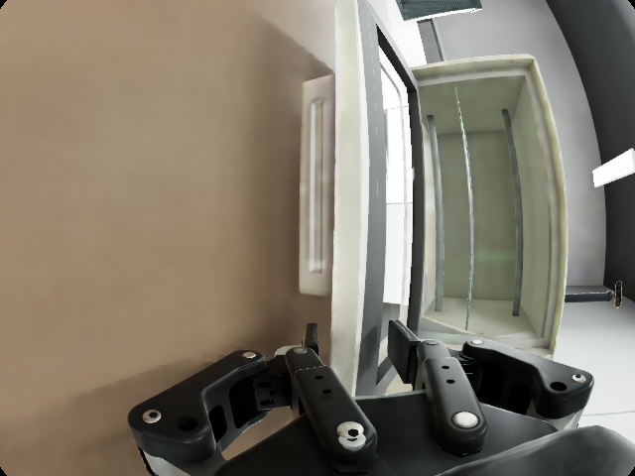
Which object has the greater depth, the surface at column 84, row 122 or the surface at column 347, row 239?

surface at column 347, row 239

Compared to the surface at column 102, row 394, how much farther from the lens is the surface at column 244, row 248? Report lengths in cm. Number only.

7.2

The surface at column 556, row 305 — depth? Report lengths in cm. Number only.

18.2

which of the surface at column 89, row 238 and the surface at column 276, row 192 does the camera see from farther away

surface at column 276, row 192

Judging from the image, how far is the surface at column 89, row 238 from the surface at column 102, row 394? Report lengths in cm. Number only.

6.5

